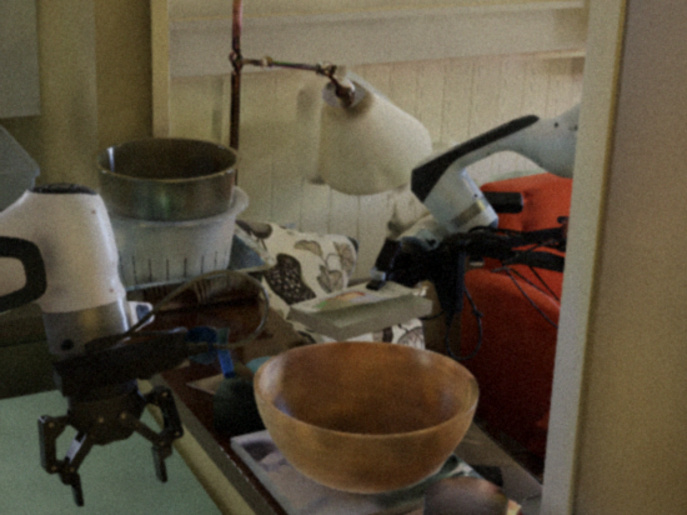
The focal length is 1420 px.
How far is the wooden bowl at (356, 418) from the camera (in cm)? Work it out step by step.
Actual size ~ 25.8 cm
Opposite edges: (261, 417), (473, 417)
Size in the image = 473 - 261 = 212 px
Distance = focal length * actual size / size in the image = 1420 * 25.8 / 212 = 172.8 cm
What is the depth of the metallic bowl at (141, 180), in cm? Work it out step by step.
Actual size ~ 21.4 cm
Opposite edges: (99, 179), (234, 179)
Size in the image = 234 - 99 = 135 px
Distance = focal length * actual size / size in the image = 1420 * 21.4 / 135 = 225.1 cm
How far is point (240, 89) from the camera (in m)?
3.369
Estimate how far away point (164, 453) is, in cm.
156.5
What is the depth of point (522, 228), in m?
3.566
